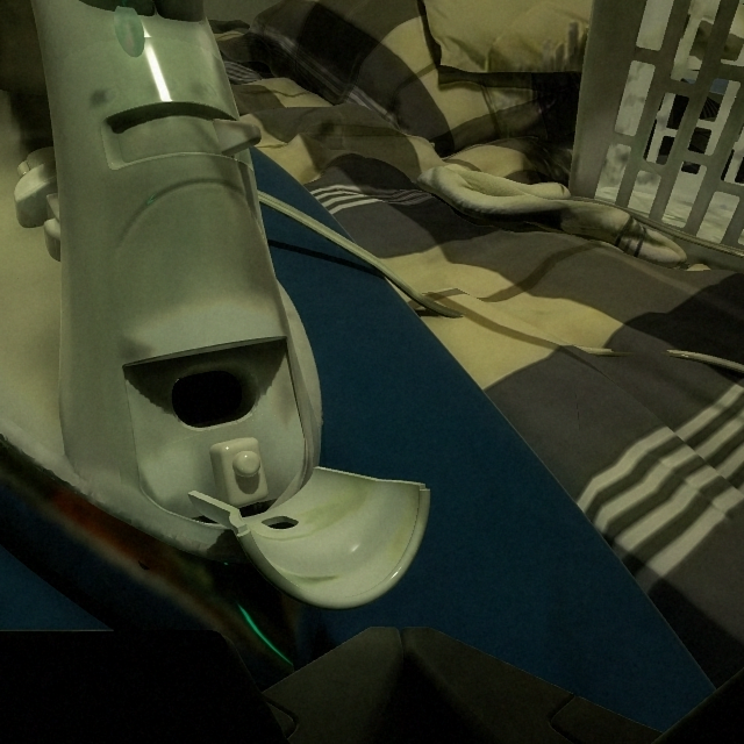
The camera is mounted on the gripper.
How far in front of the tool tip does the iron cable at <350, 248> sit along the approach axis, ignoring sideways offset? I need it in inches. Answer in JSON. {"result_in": 8.6}
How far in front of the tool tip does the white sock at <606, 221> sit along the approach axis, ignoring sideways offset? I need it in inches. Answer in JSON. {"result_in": 14.3}
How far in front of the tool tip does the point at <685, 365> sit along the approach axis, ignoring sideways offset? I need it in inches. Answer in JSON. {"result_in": 8.5}
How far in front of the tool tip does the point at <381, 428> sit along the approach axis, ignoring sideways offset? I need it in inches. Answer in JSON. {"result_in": 4.6}
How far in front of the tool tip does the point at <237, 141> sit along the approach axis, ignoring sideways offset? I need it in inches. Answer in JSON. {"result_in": 1.2}
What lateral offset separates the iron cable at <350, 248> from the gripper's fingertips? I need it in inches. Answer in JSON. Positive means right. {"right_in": -0.6}
